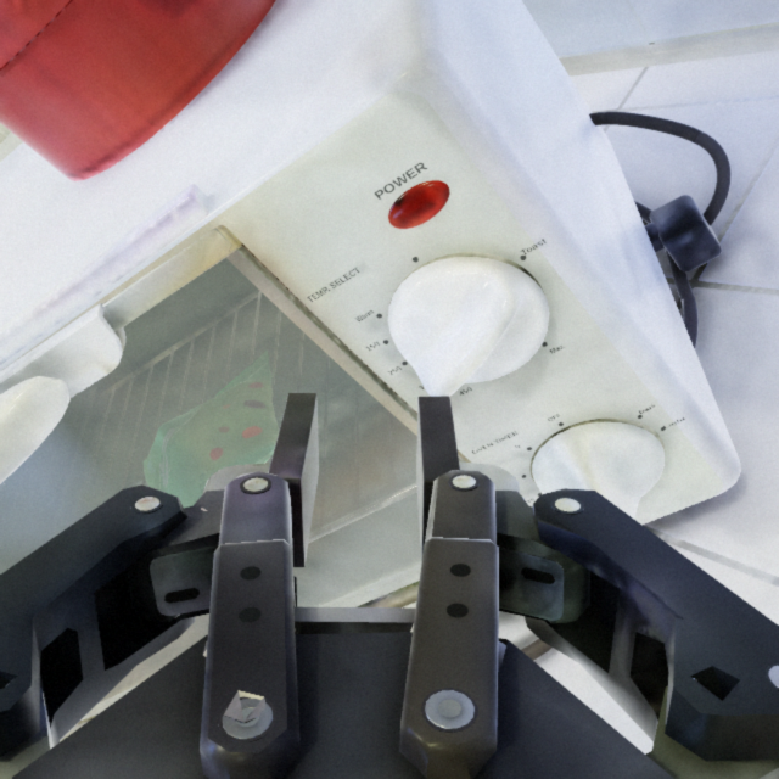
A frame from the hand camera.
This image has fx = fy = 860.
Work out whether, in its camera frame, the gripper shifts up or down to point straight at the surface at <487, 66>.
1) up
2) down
1
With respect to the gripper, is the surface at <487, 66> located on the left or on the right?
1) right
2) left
1
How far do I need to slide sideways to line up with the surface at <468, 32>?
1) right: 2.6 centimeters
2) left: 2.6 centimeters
1
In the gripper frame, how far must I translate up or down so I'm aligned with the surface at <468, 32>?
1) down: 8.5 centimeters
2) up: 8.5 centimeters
2
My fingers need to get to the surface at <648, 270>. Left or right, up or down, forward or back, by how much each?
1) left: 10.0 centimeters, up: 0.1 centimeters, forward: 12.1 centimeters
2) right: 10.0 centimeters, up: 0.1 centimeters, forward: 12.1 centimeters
2
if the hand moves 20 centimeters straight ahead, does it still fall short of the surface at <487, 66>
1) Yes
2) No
2
